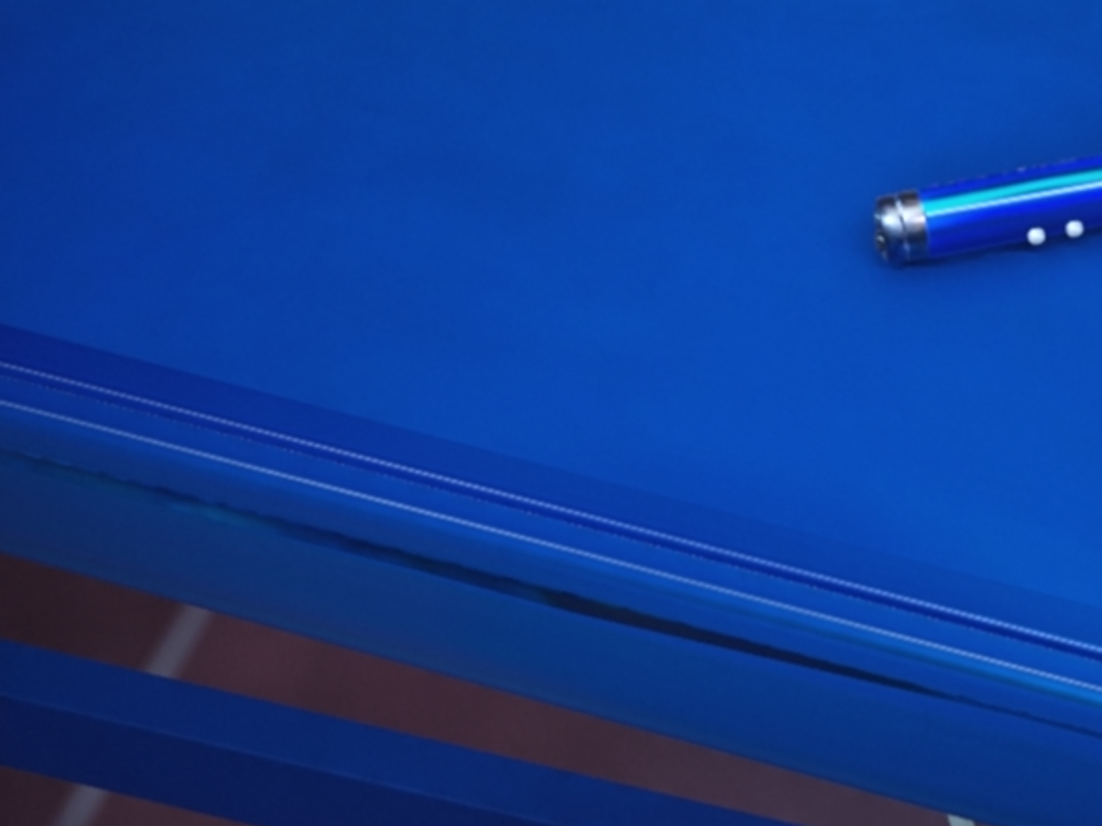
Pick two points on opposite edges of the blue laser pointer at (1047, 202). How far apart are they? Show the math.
Actual span ≈ 1.3 cm
Endpoints: (1040, 164), (1053, 235)
Apparent span = √((1053 − 1040)² + (235 − 164)²) = 72 px
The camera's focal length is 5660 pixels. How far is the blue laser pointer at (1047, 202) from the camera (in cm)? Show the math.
Depth = focal length × actual span ÷ apparent span = 5660 × 1.3 ÷ 72 = 102.2 cm
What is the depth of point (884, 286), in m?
1.014
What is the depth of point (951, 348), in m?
1.004
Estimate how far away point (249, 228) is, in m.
1.031
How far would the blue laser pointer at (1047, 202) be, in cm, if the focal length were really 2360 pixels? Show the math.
Depth = focal length × actual span ÷ apparent span = 2360 × 1.3 ÷ 72 = 42.6 cm
